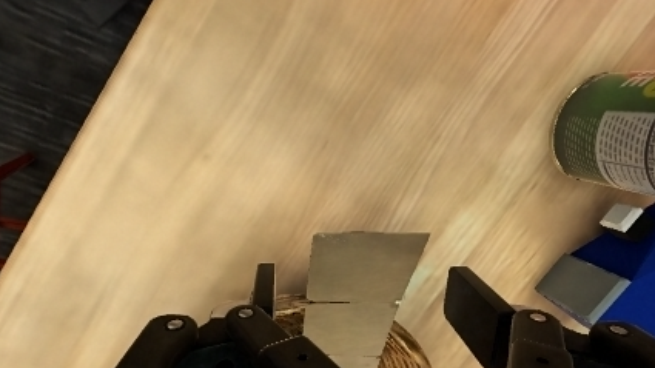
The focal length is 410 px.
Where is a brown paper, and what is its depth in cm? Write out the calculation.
Location: (336, 285)
Edges: (306, 295), (399, 305)
Apparent size = sqrt((399 - 306)**2 + (305 - 295)**2) = 94 px
True size ~ 4.4 cm
Distance from the camera = focal length * true size / apparent size = 410 * 4.4 / 94 = 19.2 cm
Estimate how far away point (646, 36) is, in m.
0.247
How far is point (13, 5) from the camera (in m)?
1.027
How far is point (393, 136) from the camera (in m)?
0.239
